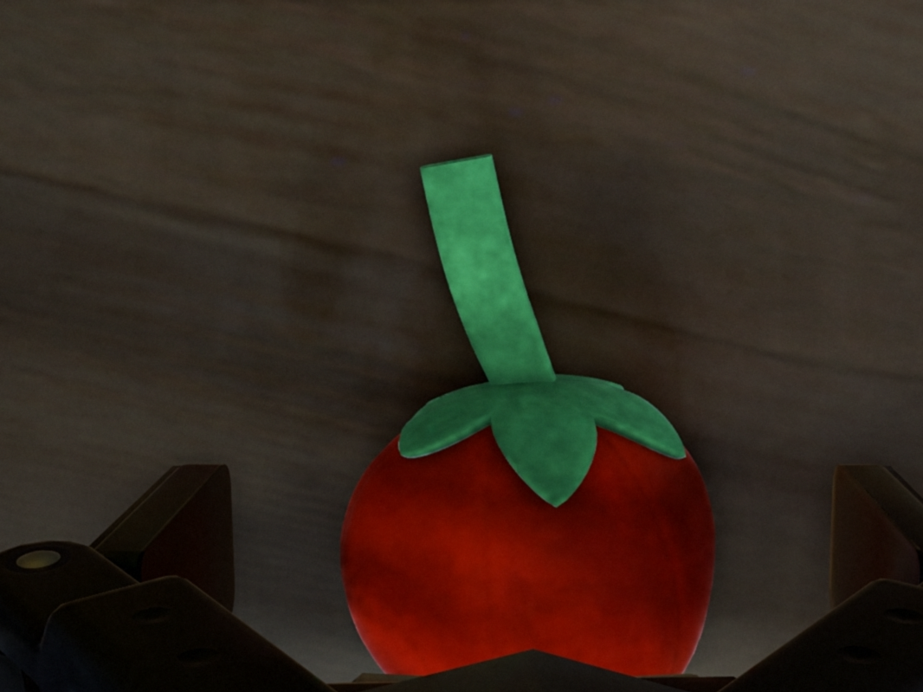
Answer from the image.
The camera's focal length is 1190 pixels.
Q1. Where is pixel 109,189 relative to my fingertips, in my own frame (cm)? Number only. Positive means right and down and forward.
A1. (-6.4, -4.6, +1.4)

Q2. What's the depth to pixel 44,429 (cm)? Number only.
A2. 19.5

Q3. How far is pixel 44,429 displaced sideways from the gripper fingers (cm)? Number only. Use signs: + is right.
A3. -8.0

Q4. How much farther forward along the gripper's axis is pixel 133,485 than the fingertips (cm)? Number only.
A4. 2.3

